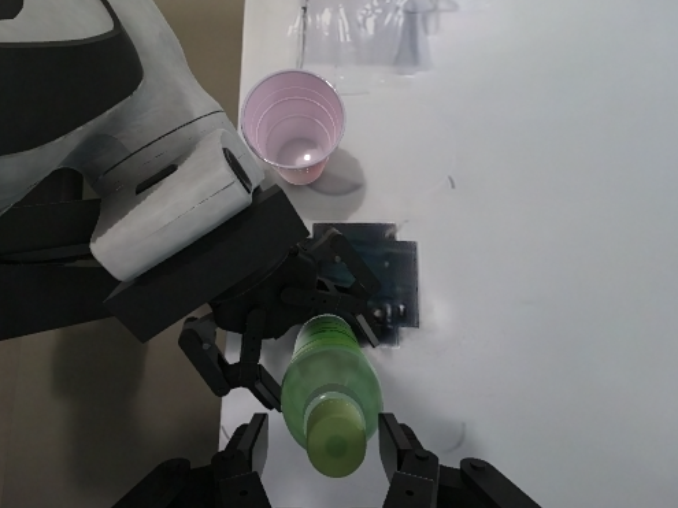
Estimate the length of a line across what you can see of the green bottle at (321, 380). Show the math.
True size ≈ 5.9 cm
Edge pixels: (281, 386), (376, 374)
Size in the image = √((376 - 281)² + (386 - 374)²) = 96 px
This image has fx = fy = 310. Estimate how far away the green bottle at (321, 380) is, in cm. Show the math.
Depth = focal length × true size / size in the image = 310 × 5.9 / 96 = 19.1 cm
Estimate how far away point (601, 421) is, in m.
0.35
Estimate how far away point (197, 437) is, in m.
1.06
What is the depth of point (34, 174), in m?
0.11
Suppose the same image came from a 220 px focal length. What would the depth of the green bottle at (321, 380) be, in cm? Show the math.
Depth = focal length × true size / size in the image = 220 × 5.9 / 96 = 13.5 cm
